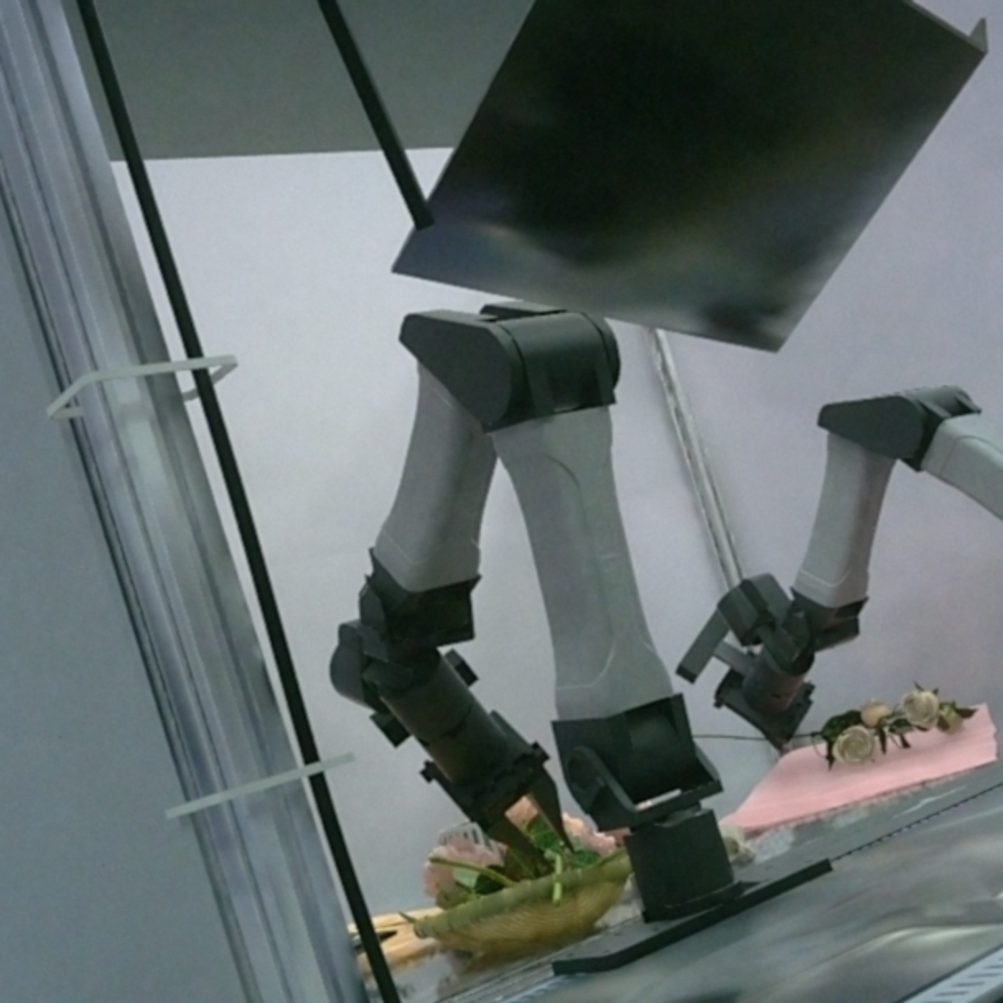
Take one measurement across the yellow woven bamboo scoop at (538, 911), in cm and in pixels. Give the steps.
Real size ≈ 14.2 cm
Endpoints: (437, 940), (624, 887)
Size in the image = √((624 − 437)² + (940 − 887)²) = 194 px
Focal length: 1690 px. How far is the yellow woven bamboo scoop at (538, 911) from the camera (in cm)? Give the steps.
Depth = focal length × real size ÷ size in the image = 1690 × 14.2 ÷ 194 = 123.7 cm
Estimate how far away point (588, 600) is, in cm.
107.6
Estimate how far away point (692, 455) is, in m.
2.30
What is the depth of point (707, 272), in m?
0.82
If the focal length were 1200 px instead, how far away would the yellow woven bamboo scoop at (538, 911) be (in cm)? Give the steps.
Depth = focal length × real size ÷ size in the image = 1200 × 14.2 ÷ 194 = 87.8 cm
